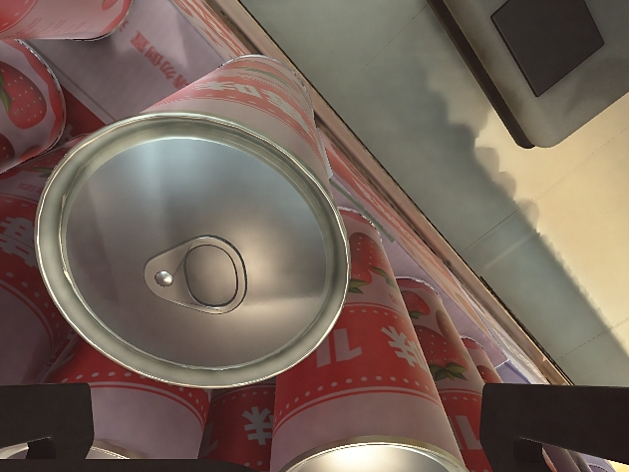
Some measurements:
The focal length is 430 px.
the surface at (363, 237) in-plane gripper correction = 5 cm to the right, 3 cm up
the surface at (14, 23) in-plane gripper correction = 11 cm to the left, 12 cm up
fingertips to the surface at (14, 23) along approach axis = 9 cm
